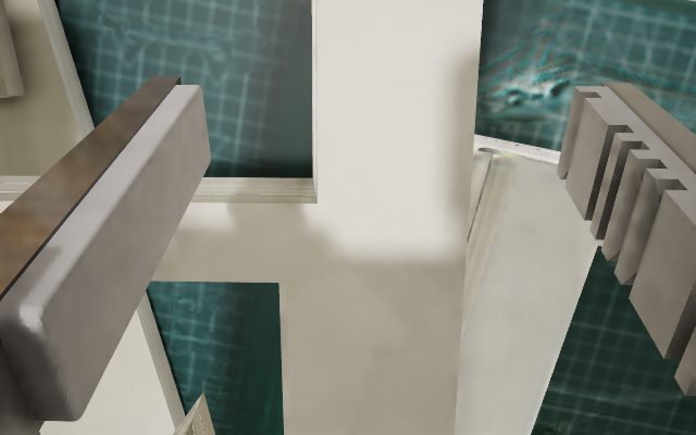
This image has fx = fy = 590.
Is the spot at (87, 125) left or right of the gripper, and by how much in m? Tell me briefly. Answer: About 0.134 m left, I think.
Is the spot at (122, 78) less than 0.1 m away from the gripper tips or not? Answer yes or no. Answer: no
Tell me the gap between the fingertips and the spot at (459, 133). Report lengths in m. Tell me briefly. Answer: Around 0.020 m, I'd say.
How far forward must the end effector still travel before its fingertips draw even with the spot at (87, 125) in m? Tell me briefly. Answer: The spot at (87, 125): 0.184 m.
